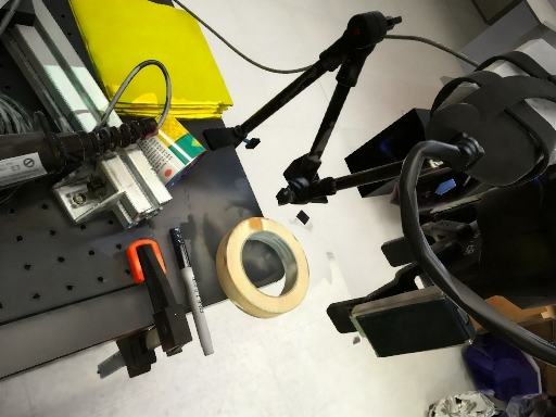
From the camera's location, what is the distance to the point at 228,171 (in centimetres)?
53.1

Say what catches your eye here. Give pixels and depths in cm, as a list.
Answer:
- black cylinder [51, 151]: 33.1 cm
- marker [198, 313]: 41.0 cm

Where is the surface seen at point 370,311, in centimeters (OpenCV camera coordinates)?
(5.2, 5.8, 23.6)

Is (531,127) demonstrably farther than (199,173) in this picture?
No

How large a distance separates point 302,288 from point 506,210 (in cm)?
29.6

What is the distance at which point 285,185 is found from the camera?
1640 mm

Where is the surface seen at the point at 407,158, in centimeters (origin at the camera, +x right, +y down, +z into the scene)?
(4.0, -1.5, 12.8)

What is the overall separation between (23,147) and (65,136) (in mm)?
33

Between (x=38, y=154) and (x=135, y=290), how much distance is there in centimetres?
14.7

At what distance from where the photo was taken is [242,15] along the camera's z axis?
197.6 cm

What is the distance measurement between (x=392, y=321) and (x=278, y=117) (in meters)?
1.64

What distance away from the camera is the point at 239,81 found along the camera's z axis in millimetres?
1750

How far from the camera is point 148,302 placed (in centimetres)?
39.7

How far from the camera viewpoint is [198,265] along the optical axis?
1.463 ft

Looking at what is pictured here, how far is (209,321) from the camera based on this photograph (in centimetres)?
120.2

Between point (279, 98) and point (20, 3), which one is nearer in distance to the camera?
point (20, 3)

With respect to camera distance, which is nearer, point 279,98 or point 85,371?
point 279,98

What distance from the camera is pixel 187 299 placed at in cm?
42.2
